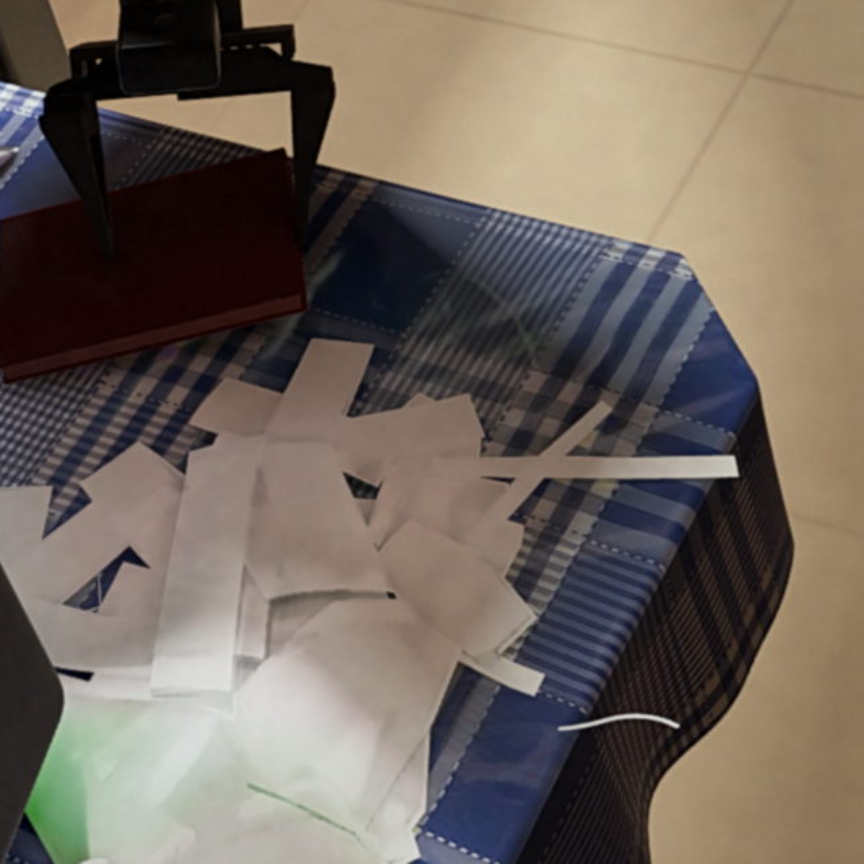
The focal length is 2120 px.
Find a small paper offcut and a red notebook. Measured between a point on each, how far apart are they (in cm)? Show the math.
Small paper offcut: pixel (469, 600), depth ≈ 87.9 cm
Red notebook: pixel (224, 269), depth ≈ 100.2 cm
Difference across the image ≈ 18.1 cm
Depth difference = 100.2 - 87.9 = 12.3 cm
Straight-line distance = sqrt(difference across the image^2 + depth difference^2) = sqrt(18.1^2 + 12.3^2) = 21.9 cm
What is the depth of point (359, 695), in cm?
85.3
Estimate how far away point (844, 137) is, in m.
2.047
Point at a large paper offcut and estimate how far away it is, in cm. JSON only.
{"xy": [220, 466], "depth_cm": 94.3}
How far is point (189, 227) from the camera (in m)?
1.028
